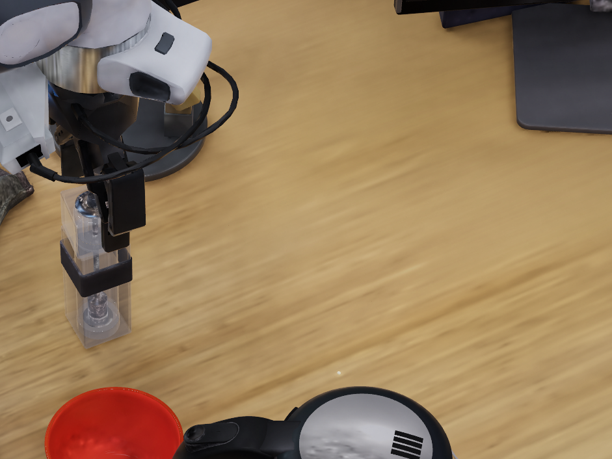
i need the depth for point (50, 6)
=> Around 1.50 meters.
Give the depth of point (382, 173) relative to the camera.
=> Around 2.01 meters.
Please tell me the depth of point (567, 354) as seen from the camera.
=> Around 1.88 meters.
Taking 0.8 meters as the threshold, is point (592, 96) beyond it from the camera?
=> Yep.
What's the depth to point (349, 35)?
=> Around 2.14 meters.
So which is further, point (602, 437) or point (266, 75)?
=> Point (266, 75).
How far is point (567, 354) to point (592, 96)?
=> Around 0.32 meters.
